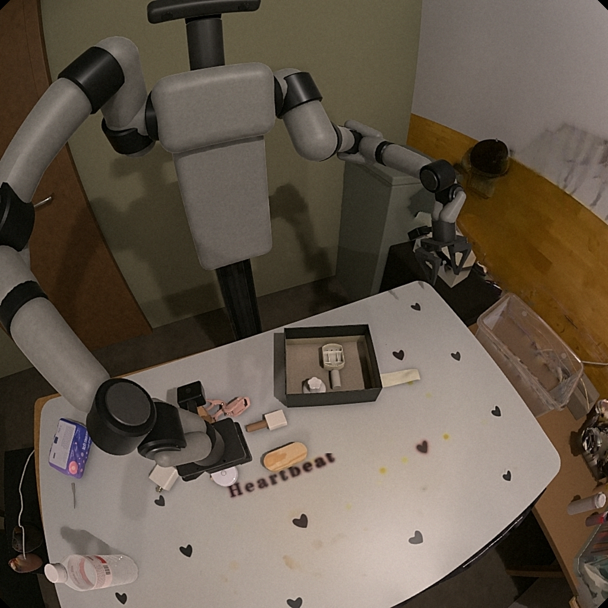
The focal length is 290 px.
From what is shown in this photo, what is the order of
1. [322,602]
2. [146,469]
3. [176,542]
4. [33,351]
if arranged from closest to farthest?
[33,351], [322,602], [176,542], [146,469]

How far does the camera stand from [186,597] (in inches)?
11.99

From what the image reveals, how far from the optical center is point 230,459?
0.351 m

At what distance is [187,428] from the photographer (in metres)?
0.310

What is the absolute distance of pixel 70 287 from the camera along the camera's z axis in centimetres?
117.4

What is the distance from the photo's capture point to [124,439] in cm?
20.6

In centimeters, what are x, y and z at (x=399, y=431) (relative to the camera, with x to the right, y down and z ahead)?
(20.1, 26.8, 54.7)

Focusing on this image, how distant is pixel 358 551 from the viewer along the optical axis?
386 mm

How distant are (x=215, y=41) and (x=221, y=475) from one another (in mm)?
756

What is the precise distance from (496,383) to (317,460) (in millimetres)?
483

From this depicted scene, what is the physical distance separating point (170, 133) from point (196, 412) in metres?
0.418

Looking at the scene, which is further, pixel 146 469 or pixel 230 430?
pixel 146 469

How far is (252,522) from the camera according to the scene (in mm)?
426

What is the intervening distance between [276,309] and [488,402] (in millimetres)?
1350

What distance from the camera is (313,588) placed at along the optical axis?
0.337m

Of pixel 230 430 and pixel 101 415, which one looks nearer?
pixel 101 415

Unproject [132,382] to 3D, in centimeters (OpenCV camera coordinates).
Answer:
(-17.0, 7.8, 24.7)
